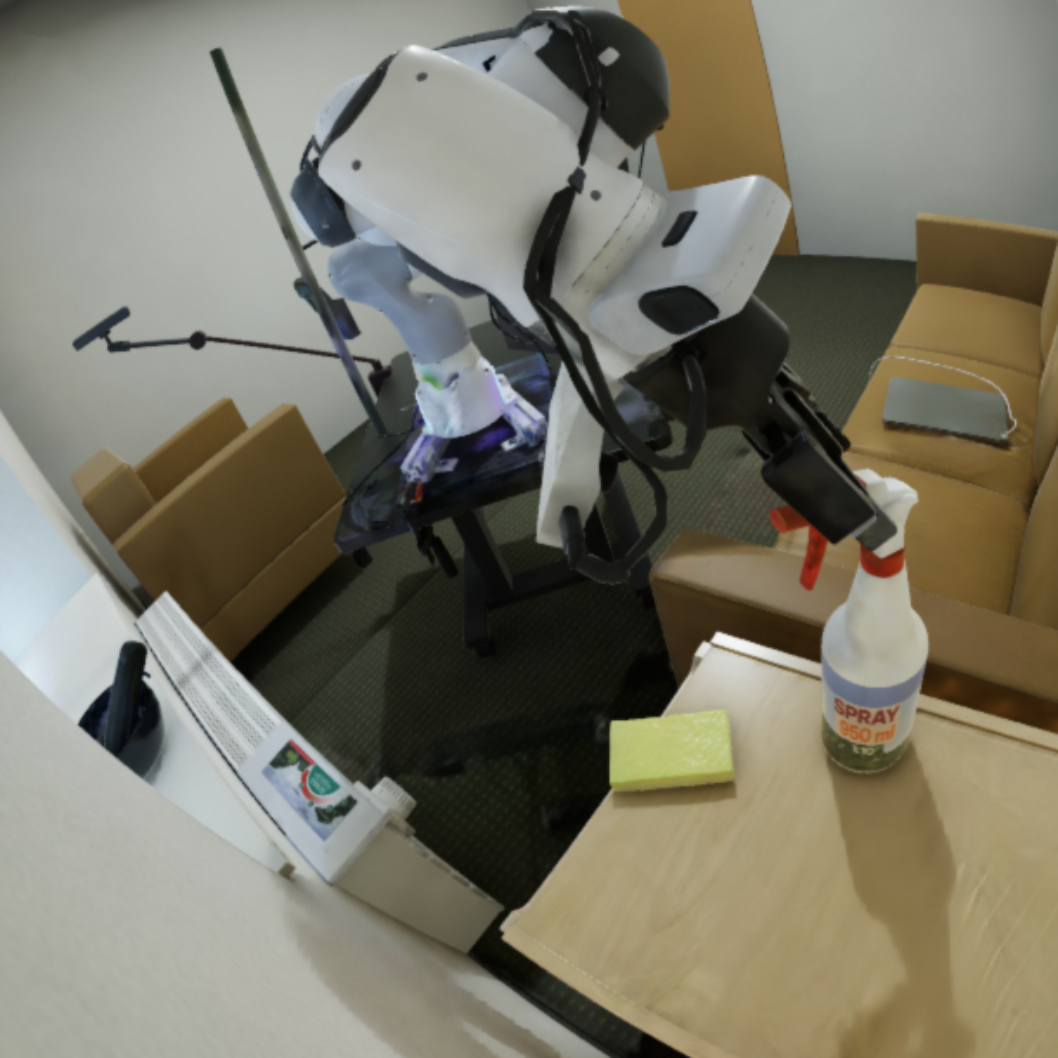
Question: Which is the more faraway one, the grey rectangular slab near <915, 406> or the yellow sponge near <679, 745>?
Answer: the grey rectangular slab

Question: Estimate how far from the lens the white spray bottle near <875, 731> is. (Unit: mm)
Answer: about 455 mm

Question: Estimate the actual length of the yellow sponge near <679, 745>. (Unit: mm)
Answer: about 116 mm

